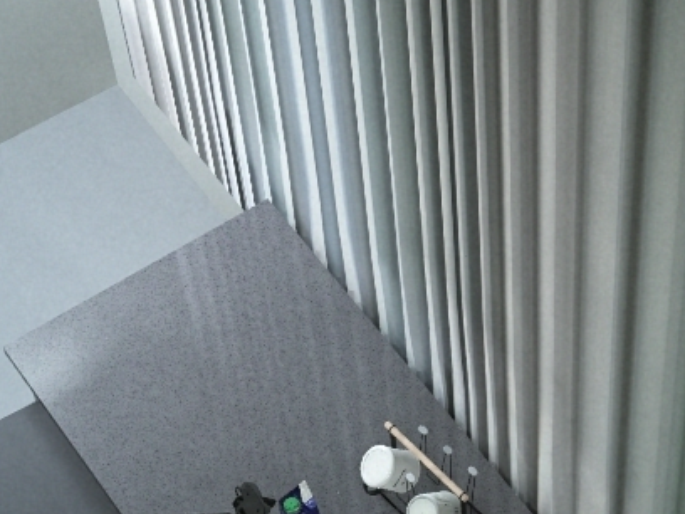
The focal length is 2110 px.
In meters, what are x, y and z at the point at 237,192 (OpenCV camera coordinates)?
(-0.266, -0.164, 5.343)

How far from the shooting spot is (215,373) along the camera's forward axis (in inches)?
187.47

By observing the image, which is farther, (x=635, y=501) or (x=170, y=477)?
(x=170, y=477)

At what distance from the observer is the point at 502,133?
12.015ft

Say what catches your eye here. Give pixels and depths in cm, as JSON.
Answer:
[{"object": "black wire cup rack", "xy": [450, 484], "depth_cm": 432.9}, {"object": "white mug", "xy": [393, 471], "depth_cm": 438.7}]

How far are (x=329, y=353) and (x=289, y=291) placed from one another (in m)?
0.205

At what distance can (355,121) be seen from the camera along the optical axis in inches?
169.37

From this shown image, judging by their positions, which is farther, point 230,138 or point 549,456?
point 230,138

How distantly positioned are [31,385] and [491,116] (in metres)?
1.566

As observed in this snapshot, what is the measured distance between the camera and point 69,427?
185.06 inches

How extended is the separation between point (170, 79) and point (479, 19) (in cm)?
198.3

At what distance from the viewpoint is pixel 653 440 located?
374.1cm

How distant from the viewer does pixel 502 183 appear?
3774mm

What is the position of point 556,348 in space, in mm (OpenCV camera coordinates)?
(398, 170, 3936)

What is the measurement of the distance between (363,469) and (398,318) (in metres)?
0.407

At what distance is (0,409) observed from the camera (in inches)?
226.77

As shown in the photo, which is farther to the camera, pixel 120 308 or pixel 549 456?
pixel 120 308

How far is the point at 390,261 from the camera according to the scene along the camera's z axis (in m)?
4.541
